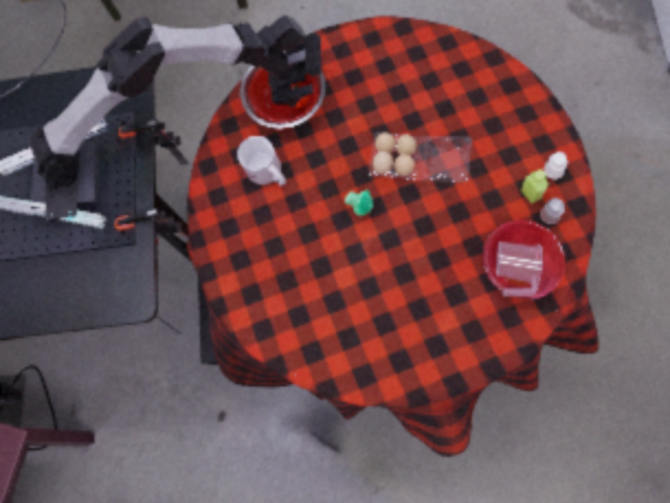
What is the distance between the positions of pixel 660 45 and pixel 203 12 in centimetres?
164.1

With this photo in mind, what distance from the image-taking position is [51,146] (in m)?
1.399

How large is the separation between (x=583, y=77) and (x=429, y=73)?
988 millimetres

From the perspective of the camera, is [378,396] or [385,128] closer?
[378,396]

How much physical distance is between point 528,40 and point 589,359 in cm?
108.6

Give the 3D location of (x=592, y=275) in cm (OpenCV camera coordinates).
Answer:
(78.6, 6.4, 229.5)

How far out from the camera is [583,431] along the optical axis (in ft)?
7.191

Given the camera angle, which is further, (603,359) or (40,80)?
(603,359)

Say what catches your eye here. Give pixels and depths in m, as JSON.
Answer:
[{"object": "clear egg carton", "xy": [442, 152], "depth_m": 1.643}]

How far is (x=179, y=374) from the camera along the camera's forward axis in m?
2.333

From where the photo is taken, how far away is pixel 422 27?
5.711ft

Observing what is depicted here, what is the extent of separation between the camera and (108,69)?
131.6 centimetres

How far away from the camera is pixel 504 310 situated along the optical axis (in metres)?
1.558

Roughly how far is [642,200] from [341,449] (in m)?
1.206

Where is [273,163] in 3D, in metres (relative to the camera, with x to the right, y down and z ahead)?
(-0.137, -0.198, 1.606)

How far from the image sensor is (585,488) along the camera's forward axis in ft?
7.075

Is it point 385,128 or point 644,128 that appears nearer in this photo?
point 385,128

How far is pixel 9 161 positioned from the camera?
61.92 inches
